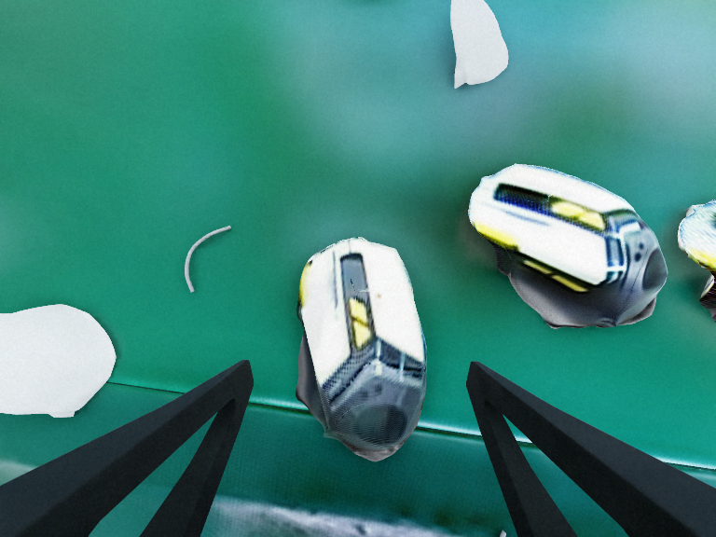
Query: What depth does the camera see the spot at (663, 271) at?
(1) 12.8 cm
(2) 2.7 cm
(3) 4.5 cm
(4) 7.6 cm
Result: (1)
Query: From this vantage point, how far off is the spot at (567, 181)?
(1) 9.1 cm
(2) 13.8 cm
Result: (2)
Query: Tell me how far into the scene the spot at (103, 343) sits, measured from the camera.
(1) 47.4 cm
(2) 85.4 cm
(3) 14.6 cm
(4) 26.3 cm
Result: (3)
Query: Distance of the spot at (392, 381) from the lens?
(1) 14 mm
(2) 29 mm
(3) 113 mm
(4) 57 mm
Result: (3)
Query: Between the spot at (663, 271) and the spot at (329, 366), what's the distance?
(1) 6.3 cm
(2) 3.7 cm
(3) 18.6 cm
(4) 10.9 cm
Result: (3)
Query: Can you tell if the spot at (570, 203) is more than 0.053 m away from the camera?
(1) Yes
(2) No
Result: (1)
